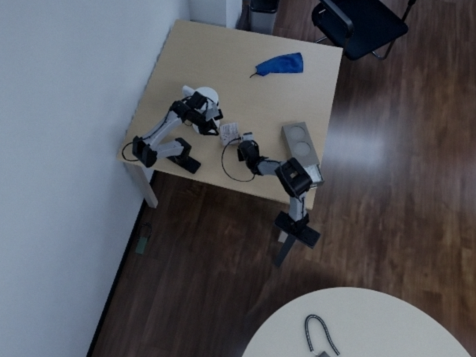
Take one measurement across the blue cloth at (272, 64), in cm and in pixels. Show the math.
Actual size ≈ 27.1 cm
Edges: (255, 66), (303, 62)
Size in the image = √((303 − 255)² + (66 − 62)²) = 48 px
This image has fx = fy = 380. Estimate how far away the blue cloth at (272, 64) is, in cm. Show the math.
Depth = focal length × actual size / size in the image = 380 × 27.1 / 48 = 214.5 cm
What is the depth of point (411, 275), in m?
2.349
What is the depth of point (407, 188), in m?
2.588
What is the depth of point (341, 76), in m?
3.011
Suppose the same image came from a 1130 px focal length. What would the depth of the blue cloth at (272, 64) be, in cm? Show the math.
Depth = focal length × actual size / size in the image = 1130 × 27.1 / 48 = 638.0 cm
